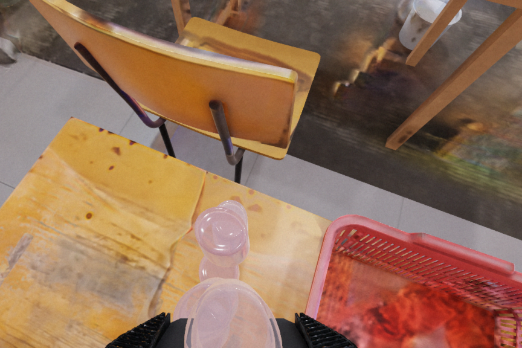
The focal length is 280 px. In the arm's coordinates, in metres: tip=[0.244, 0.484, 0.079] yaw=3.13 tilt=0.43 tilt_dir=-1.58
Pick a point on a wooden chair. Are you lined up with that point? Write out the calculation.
Wooden chair: pixel (248, 69)
Going straight down, the gripper lands at: (233, 310)
Error right in the picture ≈ 0.017 m
Error up in the picture ≈ 0.253 m
Picture right, in the arm's axes = (cos(yaw), sin(yaw)) = (cos(3.13), sin(3.13)) = (-1.000, 0.012)
Picture up, in the arm's axes = (-sin(yaw), cos(yaw)) = (-0.012, -1.000)
Move = error right × picture right + error up × picture up = 0.017 × (-1.000, 0.012) + 0.253 × (-0.012, -1.000) = (-0.020, -0.253) m
Target = tip + move = (0.244, 0.484) + (-0.020, -0.253) = (0.224, 0.231) m
Length of the move = √((-0.020)² + (-0.253)²) = 0.254 m
Lined up (within 0.02 m)? 0.254 ≥ 0.02, so no
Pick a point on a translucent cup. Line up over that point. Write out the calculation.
Translucent cup: pixel (212, 224)
Going straight down, the gripper lands at: (233, 310)
Error right in the picture ≈ -0.021 m
Error up in the picture ≈ 0.078 m
Picture right, in the arm's axes = (cos(yaw), sin(yaw)) = (cos(3.13), sin(3.13)) = (-1.000, 0.012)
Picture up, in the arm's axes = (-sin(yaw), cos(yaw)) = (-0.012, -1.000)
Move = error right × picture right + error up × picture up = -0.021 × (-1.000, 0.012) + 0.078 × (-0.012, -1.000) = (0.020, -0.078) m
Target = tip + move = (0.244, 0.484) + (0.020, -0.078) = (0.264, 0.406) m
Length of the move = √(0.020² + (-0.078)²) = 0.081 m
Lined up before the move (within 0.02 m)? 0.081 ≥ 0.02, so no
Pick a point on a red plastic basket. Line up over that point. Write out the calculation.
Red plastic basket: pixel (354, 296)
Going straight down, the gripper lands at: (233, 310)
Error right in the picture ≈ 0.176 m
Error up in the picture ≈ 0.008 m
Picture right, in the arm's axes = (cos(yaw), sin(yaw)) = (cos(3.13), sin(3.13)) = (-1.000, 0.012)
Picture up, in the arm's axes = (-sin(yaw), cos(yaw)) = (-0.012, -1.000)
Move = error right × picture right + error up × picture up = 0.176 × (-1.000, 0.012) + 0.008 × (-0.012, -1.000) = (-0.176, -0.006) m
Target = tip + move = (0.244, 0.484) + (-0.176, -0.006) = (0.068, 0.478) m
Length of the move = √((-0.176)² + (-0.006)²) = 0.176 m
Lined up before the move (within 0.02 m)? 0.176 ≥ 0.02, so no
